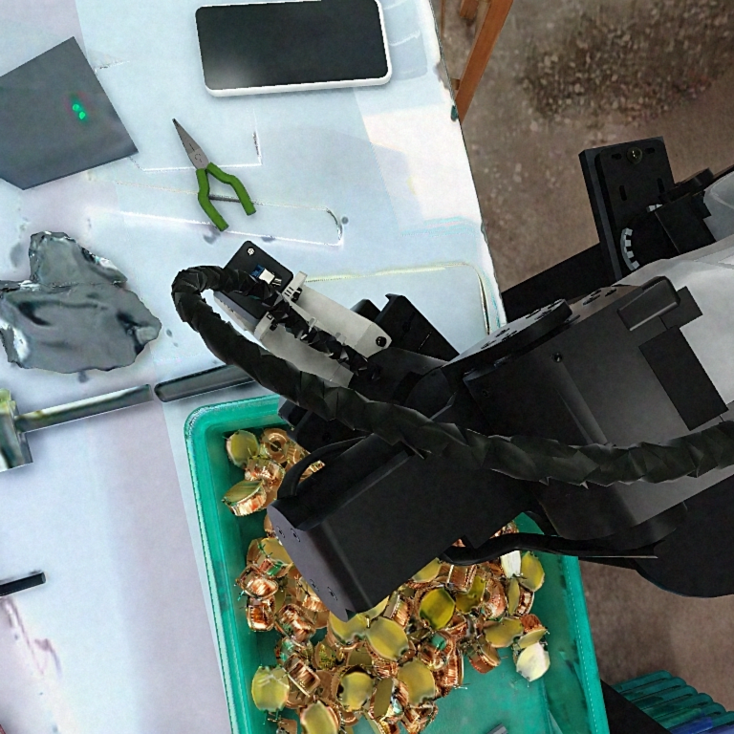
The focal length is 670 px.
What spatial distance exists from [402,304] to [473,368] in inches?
5.24

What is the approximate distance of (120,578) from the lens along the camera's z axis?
21.64 inches

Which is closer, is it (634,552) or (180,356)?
(634,552)

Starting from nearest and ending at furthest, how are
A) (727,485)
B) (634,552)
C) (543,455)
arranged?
(543,455)
(634,552)
(727,485)

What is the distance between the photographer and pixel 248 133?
59.4 centimetres

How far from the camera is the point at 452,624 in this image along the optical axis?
1.744ft

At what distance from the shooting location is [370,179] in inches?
23.95

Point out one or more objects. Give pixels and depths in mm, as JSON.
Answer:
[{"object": "green handled pliers", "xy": [248, 208], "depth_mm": 581}, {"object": "black tablet", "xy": [267, 38], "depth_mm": 591}, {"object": "dark grey square", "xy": [73, 107], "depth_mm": 565}, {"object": "grey rag", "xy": [103, 328], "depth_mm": 539}]

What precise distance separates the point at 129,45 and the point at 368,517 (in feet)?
1.710

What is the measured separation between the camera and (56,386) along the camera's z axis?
553mm

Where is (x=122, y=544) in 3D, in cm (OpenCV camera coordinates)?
(-20.1, 14.6, 55.2)

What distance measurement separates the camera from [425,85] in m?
0.623

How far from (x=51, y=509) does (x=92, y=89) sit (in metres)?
0.355

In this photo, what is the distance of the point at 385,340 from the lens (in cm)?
36.1

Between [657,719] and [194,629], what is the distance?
101.7cm

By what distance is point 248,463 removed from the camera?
555 mm

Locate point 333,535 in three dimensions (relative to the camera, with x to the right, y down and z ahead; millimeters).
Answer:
(-12, 59, 236)

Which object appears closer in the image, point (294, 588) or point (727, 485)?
point (294, 588)
